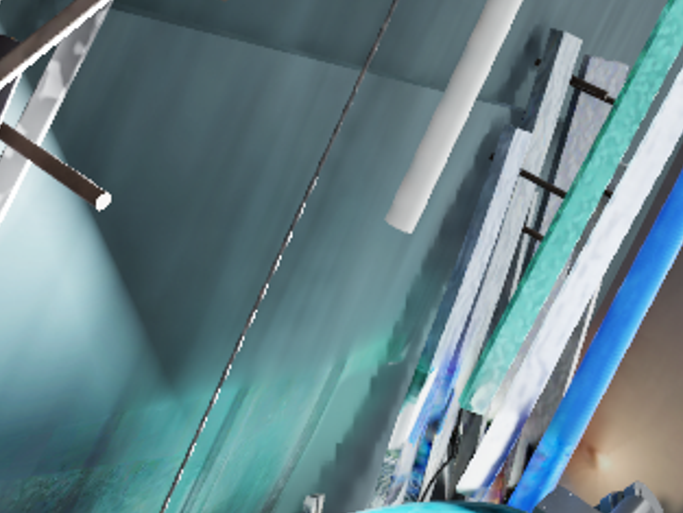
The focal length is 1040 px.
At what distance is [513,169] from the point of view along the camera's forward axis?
71.03 inches

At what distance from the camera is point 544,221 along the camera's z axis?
2107 mm

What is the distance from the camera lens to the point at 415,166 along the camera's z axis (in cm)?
80.1

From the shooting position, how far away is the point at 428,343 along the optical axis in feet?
6.105

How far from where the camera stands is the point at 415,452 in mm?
1902

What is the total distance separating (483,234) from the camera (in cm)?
181.2

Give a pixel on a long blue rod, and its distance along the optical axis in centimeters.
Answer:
(601, 361), 141.4 centimeters
